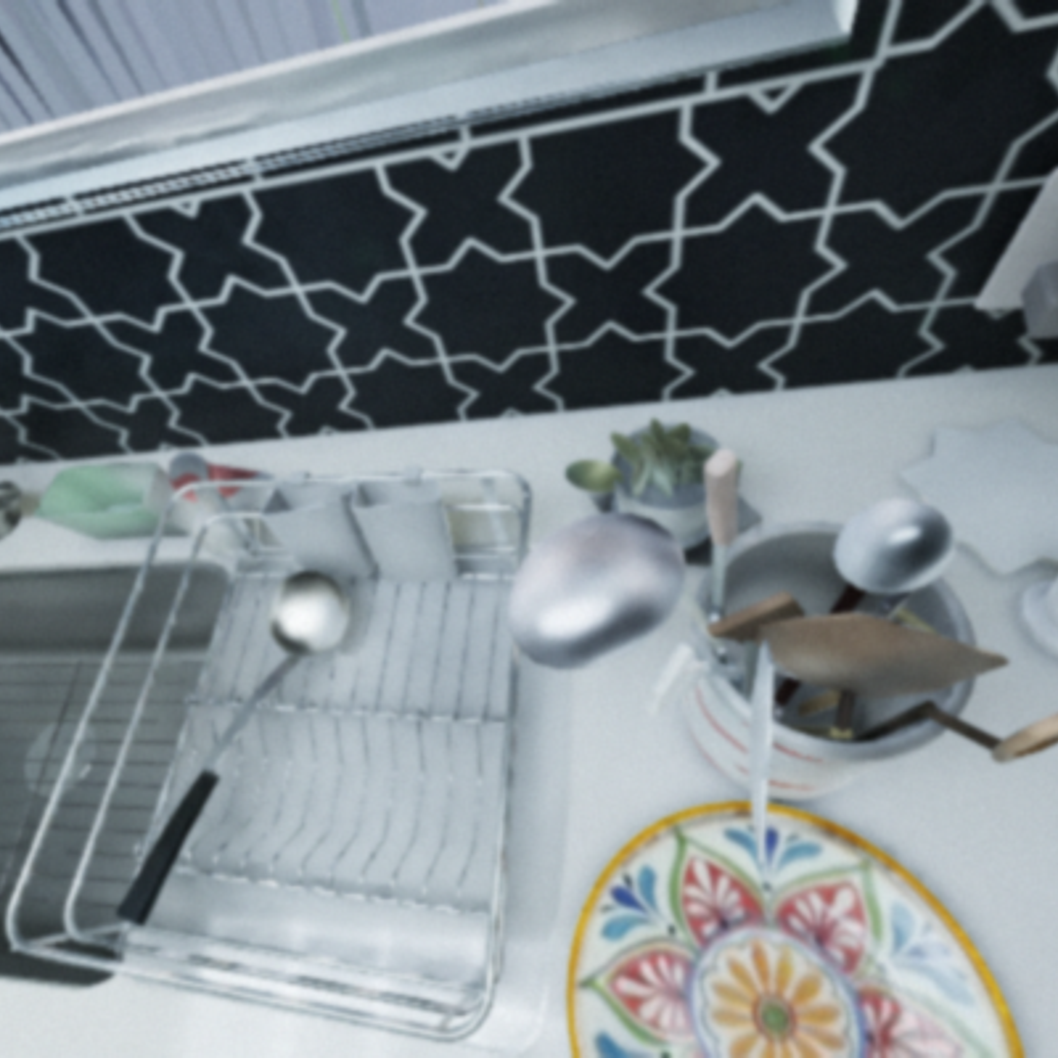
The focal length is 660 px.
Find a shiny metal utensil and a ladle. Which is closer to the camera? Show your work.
Shiny metal utensil: pixel (913, 538), depth ~ 28.3 cm
Ladle: pixel (318, 628), depth ~ 59.0 cm
Comparison: 28.3 < 59.0
Closer to the camera: shiny metal utensil
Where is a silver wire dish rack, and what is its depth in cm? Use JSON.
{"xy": [432, 1032], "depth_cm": 36.6}
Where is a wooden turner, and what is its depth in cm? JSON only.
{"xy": [808, 646], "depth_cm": 30.6}
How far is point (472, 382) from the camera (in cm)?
68.4
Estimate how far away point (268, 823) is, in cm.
57.0
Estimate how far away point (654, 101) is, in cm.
43.7
